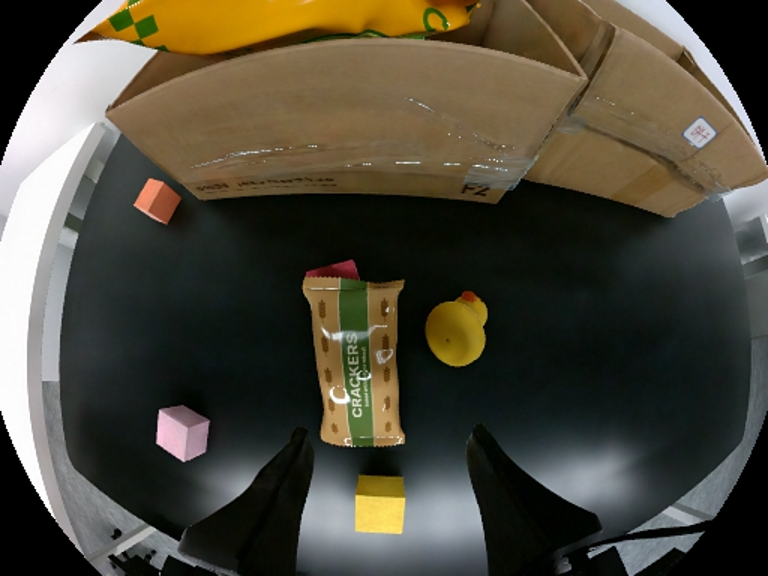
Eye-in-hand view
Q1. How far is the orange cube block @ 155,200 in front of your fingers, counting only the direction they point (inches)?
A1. 5.8

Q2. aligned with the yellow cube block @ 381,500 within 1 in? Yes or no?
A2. no

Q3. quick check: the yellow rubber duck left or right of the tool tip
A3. right

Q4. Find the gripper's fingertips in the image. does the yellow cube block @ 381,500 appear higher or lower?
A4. lower

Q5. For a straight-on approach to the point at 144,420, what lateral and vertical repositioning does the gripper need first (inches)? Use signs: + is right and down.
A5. (-10.0, 3.7)

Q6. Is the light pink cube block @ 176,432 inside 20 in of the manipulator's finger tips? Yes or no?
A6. yes

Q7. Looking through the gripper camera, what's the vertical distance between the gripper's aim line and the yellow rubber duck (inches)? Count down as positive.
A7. -0.2

